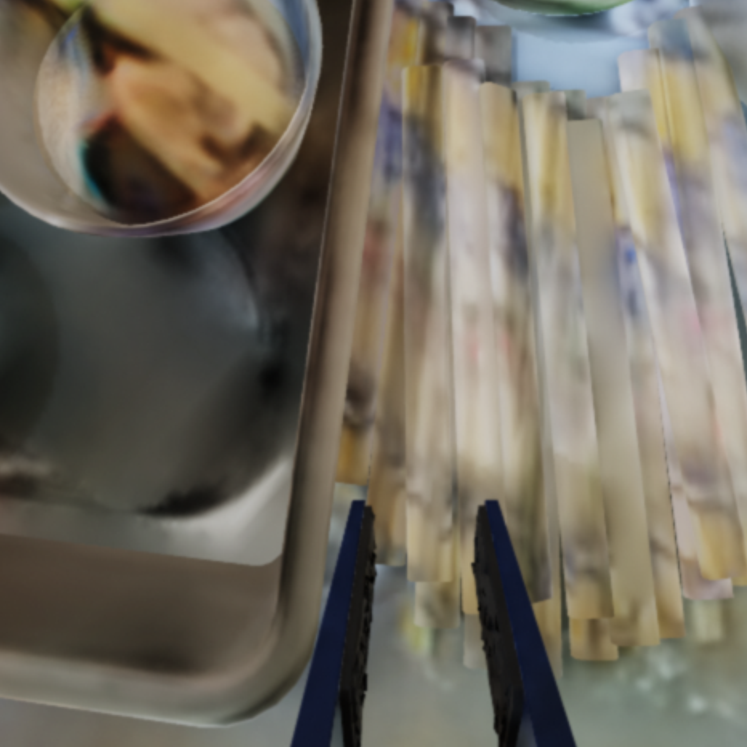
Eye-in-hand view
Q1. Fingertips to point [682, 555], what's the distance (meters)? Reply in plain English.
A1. Distance from the claw tips to point [682, 555] is estimated at 0.11 m.

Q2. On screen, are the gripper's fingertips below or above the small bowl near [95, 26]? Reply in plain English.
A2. In the photo, the gripper's fingertips are below the small bowl near [95, 26].

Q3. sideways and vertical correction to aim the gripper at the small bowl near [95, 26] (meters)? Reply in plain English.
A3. The lateral and vertical move bringing the gripper in line with the small bowl near [95, 26] is 0.12 m left and 0.15 m up.

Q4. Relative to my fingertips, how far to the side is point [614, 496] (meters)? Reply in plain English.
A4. The lateral shift required before the jaws line up with point [614, 496] is 0.07 m right.

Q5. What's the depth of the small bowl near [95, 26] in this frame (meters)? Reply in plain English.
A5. The distance from the camera to the small bowl near [95, 26] is 0.17 m.

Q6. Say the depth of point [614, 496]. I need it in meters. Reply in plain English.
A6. The photo places point [614, 496] at a depth of 0.18 m.

